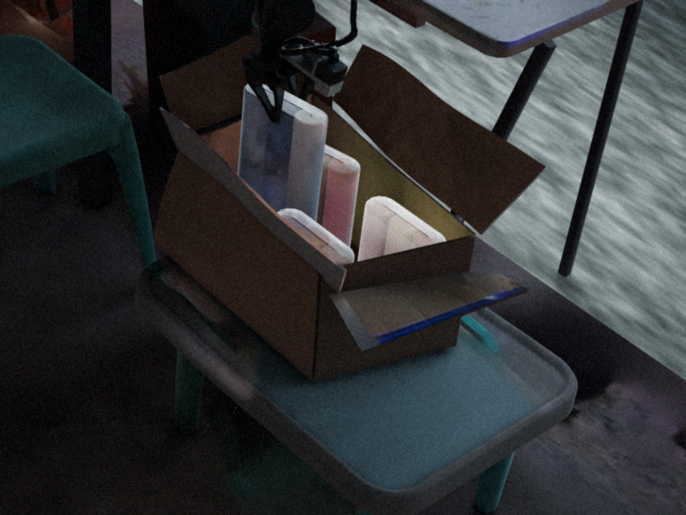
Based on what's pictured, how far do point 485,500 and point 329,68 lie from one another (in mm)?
769

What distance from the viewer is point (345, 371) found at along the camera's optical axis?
193.2cm

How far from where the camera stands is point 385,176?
2.011 meters

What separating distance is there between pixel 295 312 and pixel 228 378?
0.470 feet

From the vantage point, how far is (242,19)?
6.872ft

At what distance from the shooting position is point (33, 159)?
6.993 ft

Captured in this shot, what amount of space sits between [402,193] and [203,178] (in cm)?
30.2

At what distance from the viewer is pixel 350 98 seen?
208.6 centimetres

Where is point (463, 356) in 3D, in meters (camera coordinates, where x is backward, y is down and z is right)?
(-2.004, 0.152, 0.185)

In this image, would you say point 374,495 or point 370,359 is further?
point 370,359

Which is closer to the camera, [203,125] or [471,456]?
[471,456]

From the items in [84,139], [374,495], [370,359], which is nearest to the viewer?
[374,495]

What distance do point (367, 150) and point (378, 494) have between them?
1.811 feet

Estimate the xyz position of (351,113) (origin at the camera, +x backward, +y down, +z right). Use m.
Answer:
(-2.072, -0.228, 0.013)

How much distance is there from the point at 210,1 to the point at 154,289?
1.540 ft

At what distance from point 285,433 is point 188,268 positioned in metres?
0.359

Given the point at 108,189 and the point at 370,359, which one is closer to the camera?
the point at 370,359

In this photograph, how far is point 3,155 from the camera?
6.888 feet

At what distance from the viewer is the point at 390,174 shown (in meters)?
1.998

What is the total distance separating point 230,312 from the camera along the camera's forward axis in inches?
79.88

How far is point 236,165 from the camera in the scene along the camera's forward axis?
6.923ft

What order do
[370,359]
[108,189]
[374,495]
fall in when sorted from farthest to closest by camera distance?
[108,189]
[370,359]
[374,495]

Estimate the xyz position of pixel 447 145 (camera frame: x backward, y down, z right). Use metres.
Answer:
(-1.957, -0.168, 0.156)
